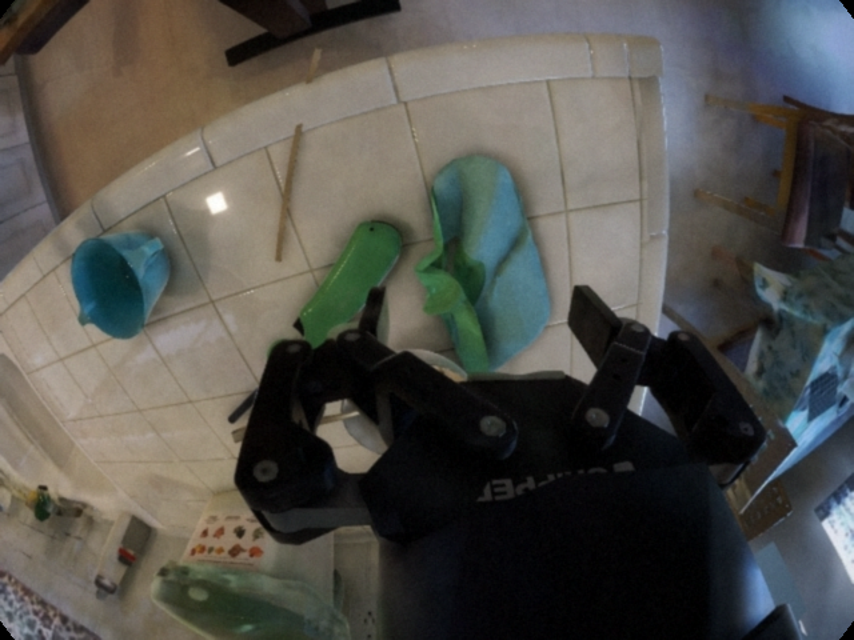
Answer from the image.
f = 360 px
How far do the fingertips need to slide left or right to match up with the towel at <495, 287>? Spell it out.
three centimetres to the right
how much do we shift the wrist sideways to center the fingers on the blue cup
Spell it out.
twenty-five centimetres to the left
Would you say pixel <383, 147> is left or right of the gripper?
left
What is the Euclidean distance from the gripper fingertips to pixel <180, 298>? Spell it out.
thirty centimetres
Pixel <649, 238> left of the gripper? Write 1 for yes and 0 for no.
0
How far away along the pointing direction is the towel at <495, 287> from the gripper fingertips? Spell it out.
eleven centimetres
